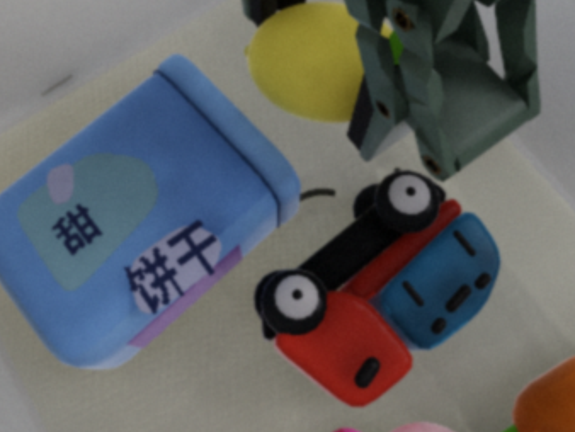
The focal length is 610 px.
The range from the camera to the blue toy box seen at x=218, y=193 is 21 centimetres.
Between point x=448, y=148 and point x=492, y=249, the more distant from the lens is point x=492, y=249.
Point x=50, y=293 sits 20 centimetres from the camera.
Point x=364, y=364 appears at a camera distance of 21 centimetres.
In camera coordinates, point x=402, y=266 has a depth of 22 centimetres.
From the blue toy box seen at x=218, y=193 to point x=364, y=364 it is 7 centimetres.
